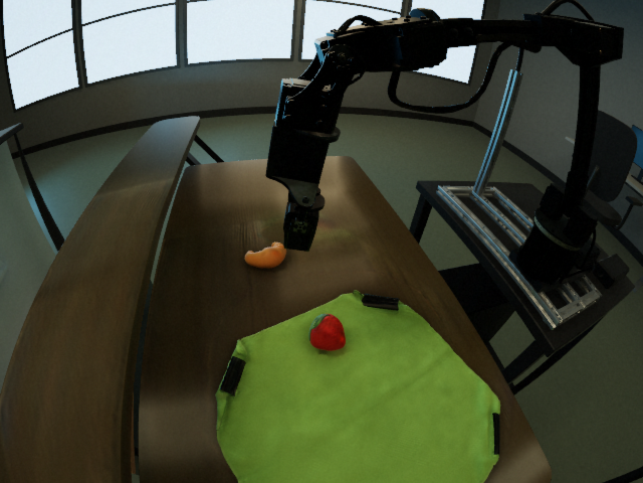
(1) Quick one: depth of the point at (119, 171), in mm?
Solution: 367 millimetres, roughly.
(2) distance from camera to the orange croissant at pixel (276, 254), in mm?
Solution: Roughly 413 millimetres.
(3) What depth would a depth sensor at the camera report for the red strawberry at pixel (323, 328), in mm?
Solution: Roughly 306 millimetres.
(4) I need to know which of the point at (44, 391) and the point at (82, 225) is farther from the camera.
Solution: The point at (82, 225), it's more distant.
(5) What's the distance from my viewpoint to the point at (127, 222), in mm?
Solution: 275 millimetres, roughly.
